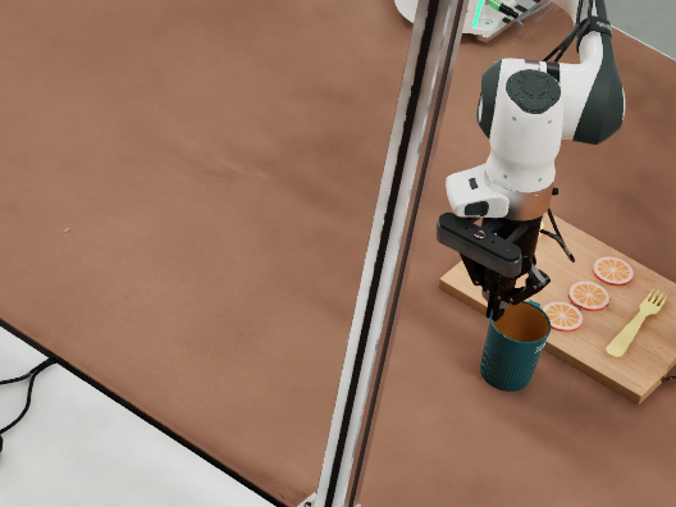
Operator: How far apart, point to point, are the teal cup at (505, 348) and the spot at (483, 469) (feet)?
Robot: About 0.5 ft, straight-line.
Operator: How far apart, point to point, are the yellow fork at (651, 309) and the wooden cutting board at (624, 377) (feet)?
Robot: About 0.5 ft, straight-line.
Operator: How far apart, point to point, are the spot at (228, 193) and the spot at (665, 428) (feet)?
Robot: About 2.3 ft, straight-line.
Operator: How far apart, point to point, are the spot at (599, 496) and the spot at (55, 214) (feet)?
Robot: About 2.8 ft, straight-line.
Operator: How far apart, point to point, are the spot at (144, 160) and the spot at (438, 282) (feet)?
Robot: About 1.5 ft, straight-line.
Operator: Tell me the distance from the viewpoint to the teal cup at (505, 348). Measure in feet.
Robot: Depth: 11.6 ft.
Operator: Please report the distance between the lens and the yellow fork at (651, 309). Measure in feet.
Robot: 12.2 ft from the camera.
